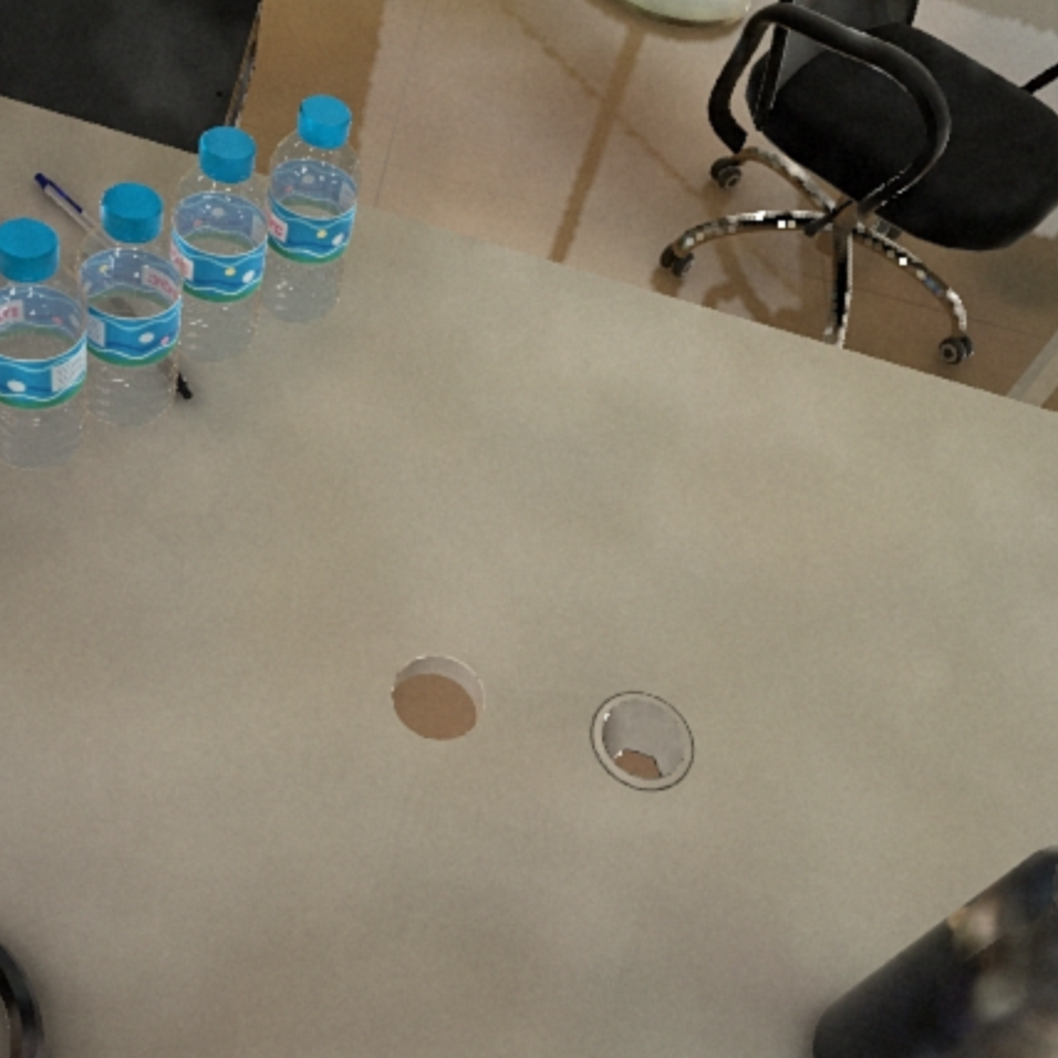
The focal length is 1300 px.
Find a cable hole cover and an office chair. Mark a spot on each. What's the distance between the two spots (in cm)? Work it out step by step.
Cable hole cover: at (652, 724), depth ~ 77.7 cm
Office chair: at (853, 53), depth ~ 173.2 cm
Offset across the image ~ 76.6 cm
Depth offset = 173.2 - 77.7 = 95.5 cm
Distance = sqrt(offset across the image**2 + depth offset**2) = sqrt(76.6**2 + 95.5**2) = 122.4 cm
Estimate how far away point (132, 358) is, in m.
0.749
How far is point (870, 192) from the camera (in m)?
1.874
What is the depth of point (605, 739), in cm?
76.2
